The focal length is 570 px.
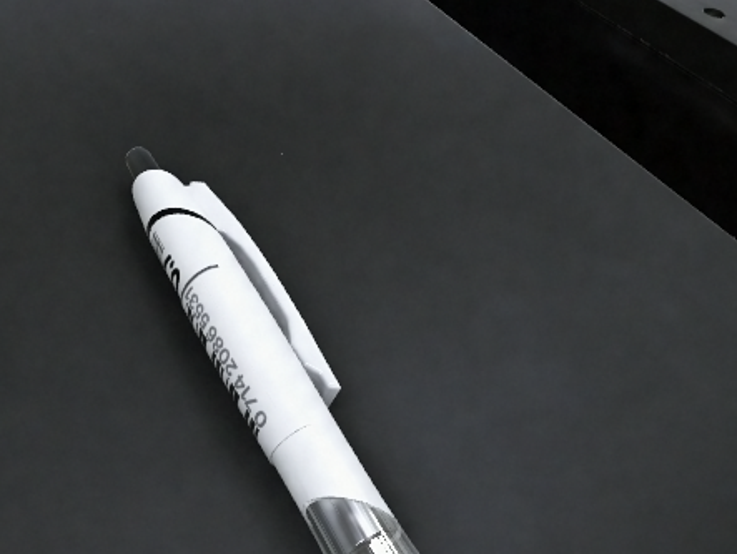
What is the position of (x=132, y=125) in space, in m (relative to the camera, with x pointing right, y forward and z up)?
(-0.047, 0.111, 0.030)

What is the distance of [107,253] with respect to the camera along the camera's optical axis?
0.286 feet

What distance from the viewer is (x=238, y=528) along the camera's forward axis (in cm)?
6.2

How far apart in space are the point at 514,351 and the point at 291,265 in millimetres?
37

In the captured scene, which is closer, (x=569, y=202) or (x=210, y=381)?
(x=210, y=381)

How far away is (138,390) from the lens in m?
0.072

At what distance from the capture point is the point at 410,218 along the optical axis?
0.106 m

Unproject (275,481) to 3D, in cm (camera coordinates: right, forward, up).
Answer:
(-1.2, 6.7, -2.6)

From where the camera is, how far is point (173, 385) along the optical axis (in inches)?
2.89

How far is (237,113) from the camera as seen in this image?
0.119 meters

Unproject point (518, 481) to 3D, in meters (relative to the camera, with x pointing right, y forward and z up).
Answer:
(0.019, 0.074, -0.027)

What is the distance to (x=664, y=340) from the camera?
0.315ft

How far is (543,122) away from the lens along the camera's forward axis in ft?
0.443

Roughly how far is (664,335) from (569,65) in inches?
5.18

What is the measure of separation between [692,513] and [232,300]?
65mm

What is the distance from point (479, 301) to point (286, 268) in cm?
3.1

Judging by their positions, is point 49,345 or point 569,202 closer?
point 49,345

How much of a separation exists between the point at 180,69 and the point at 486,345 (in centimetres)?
9.1

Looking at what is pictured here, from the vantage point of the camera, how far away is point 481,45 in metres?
0.155

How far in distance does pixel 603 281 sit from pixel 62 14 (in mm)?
134
